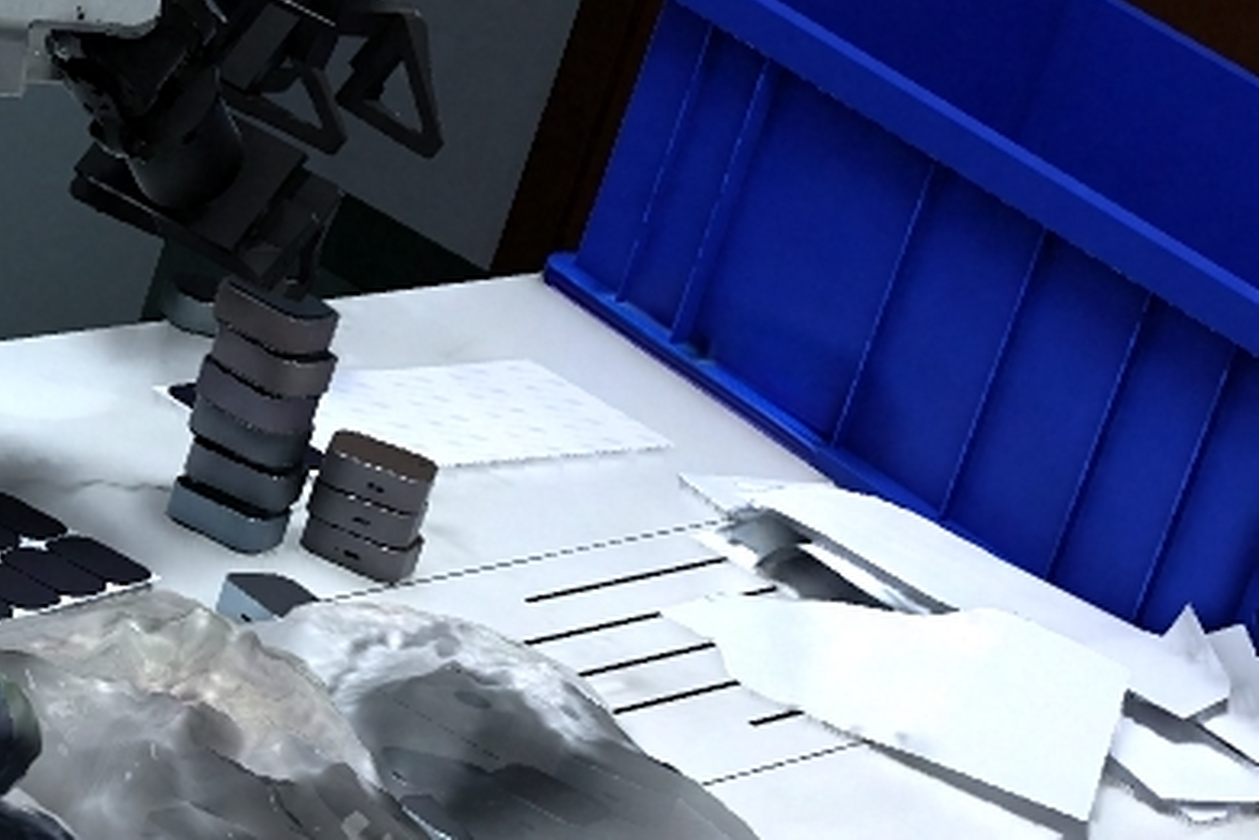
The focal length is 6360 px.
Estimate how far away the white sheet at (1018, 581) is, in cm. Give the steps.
Real size ≈ 26.7 cm
Edges: (818, 486), (1229, 682)
Size in the image = √((1229 − 818)² + (682 − 486)²) = 455 px
Distance = focal length × real size / size in the image = 6360 × 26.7 / 455 = 373.2 cm
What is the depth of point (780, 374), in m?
3.792
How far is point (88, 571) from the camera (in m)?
3.194
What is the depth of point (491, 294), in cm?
388.5
